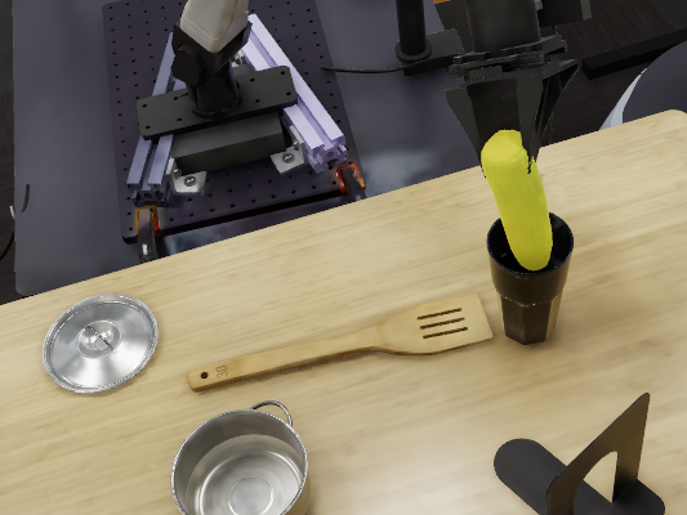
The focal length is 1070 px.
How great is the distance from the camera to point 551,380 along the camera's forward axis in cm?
101.2

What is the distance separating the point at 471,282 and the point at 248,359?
24.0 centimetres

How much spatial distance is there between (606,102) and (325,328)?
1479 mm

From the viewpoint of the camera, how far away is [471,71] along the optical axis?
0.875 meters

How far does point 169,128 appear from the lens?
1327mm

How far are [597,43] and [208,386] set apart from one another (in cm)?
172.5

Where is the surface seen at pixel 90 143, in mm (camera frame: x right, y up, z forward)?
(-335, 151, 1423)

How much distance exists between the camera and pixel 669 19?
8.213 ft

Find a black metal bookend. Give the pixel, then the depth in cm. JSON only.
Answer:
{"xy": [541, 475], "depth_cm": 95.1}

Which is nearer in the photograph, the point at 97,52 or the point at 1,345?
the point at 1,345

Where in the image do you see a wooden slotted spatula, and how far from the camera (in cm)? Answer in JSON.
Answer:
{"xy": [380, 337], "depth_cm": 105.3}

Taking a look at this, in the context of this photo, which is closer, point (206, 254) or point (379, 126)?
point (206, 254)

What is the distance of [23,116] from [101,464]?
63.4cm

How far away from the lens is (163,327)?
1.105m

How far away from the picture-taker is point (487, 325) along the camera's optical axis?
105.2 cm

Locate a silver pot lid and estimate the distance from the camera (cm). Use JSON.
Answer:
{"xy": [97, 346], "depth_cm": 109.9}

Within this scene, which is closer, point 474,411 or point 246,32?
point 474,411

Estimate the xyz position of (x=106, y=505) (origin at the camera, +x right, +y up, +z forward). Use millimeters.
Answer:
(-218, -228, 987)

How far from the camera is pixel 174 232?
4.288 feet

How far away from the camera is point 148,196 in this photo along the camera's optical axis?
1311mm
